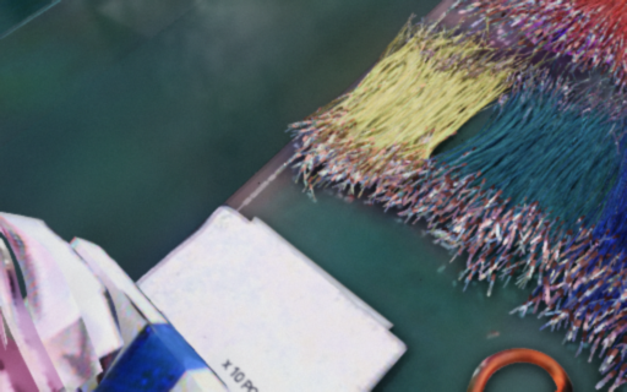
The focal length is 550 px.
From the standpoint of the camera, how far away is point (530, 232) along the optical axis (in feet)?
1.469

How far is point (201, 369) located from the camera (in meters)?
0.333

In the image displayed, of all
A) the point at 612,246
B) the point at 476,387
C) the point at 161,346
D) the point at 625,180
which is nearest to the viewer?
the point at 161,346

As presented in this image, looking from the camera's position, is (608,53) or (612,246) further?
(608,53)

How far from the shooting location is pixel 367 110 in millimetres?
566

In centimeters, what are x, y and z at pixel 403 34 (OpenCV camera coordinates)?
(10.2, -18.3, 62.4)

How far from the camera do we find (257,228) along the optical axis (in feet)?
1.641

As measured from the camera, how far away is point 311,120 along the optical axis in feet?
1.821

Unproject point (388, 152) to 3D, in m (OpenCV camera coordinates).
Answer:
(0.071, -0.041, 0.521)

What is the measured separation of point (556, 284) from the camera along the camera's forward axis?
421mm

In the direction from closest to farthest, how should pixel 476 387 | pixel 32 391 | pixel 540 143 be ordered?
pixel 32 391
pixel 476 387
pixel 540 143

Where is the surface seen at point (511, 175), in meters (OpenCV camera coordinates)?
(0.172, -0.018, 0.478)

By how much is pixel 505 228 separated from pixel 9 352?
14.13 inches

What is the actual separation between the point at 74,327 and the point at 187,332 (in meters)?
0.216

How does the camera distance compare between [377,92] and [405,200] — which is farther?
[377,92]

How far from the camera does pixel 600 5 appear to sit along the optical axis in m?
0.579

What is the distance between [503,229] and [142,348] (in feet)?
0.953

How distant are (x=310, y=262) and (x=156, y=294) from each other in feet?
0.446

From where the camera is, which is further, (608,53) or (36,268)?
(608,53)

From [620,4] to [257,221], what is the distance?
1.443 ft

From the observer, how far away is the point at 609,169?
48.3 cm

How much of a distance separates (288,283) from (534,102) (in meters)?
0.297

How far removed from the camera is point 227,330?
443 mm
